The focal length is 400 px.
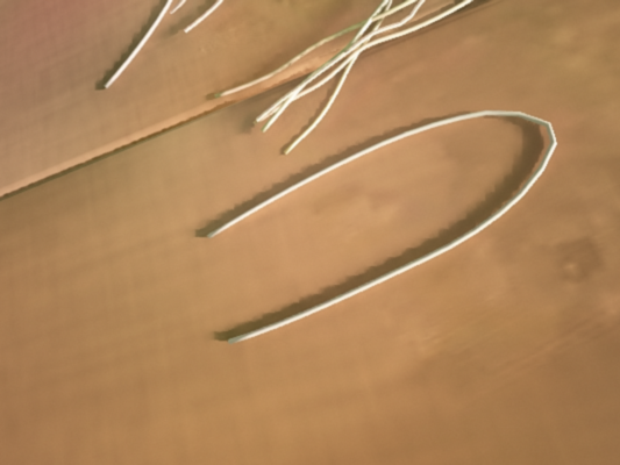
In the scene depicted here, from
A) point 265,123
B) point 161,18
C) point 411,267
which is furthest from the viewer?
point 161,18

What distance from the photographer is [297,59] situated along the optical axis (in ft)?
0.457

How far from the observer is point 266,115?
5.46 inches

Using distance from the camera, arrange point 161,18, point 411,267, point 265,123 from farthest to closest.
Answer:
point 161,18, point 265,123, point 411,267

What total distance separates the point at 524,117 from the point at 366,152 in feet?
0.151

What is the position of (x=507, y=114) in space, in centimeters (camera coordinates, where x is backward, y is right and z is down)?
(-11.7, 5.8, -3.5)

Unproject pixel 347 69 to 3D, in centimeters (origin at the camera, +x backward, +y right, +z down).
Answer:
(-13.5, 1.3, -5.5)

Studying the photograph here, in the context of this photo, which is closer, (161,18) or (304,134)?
(304,134)

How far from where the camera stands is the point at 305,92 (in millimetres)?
136

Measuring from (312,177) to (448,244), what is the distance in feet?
0.152

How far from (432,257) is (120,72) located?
0.459 ft

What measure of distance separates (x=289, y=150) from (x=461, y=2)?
7.4cm

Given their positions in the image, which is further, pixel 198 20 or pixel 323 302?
pixel 198 20

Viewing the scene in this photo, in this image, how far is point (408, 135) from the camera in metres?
0.124

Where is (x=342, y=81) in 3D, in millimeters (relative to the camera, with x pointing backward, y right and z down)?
(-135, 11, -51)

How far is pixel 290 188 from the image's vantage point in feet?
0.423

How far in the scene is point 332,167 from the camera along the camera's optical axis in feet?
0.417

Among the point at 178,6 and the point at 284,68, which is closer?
the point at 284,68

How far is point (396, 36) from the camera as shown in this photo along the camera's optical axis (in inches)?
5.26

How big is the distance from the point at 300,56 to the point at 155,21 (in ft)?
0.222

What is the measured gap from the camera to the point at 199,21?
0.506 ft

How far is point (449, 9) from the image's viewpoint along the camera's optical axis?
0.429 ft

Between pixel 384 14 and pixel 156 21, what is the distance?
0.093 meters
